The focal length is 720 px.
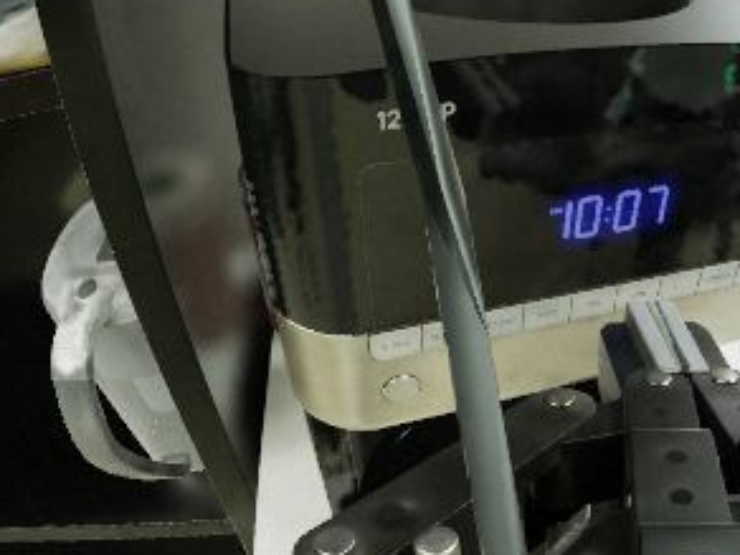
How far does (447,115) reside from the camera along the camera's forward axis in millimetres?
173

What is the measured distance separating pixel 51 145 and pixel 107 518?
0.366 metres

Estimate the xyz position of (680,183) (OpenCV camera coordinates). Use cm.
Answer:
(9.2, -2.9, 20.0)

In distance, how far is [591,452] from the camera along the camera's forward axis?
11.0 cm

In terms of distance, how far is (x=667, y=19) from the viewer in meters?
0.187

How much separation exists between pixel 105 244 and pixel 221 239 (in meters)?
0.092

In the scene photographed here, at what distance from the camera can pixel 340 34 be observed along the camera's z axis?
0.607 feet

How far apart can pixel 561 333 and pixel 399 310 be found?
5.8 centimetres

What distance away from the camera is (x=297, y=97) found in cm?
16.6

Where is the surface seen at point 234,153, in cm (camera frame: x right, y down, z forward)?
(-11.6, -10.5, 60.1)

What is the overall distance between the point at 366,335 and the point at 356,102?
75mm

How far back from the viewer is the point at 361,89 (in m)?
0.165

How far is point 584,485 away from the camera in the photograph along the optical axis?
112 millimetres

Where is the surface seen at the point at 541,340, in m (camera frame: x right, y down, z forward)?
(0.056, 0.021, 0.230)

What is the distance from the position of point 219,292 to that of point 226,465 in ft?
0.413

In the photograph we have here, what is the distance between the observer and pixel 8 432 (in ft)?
2.418

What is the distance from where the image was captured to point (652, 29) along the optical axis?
18.0 cm
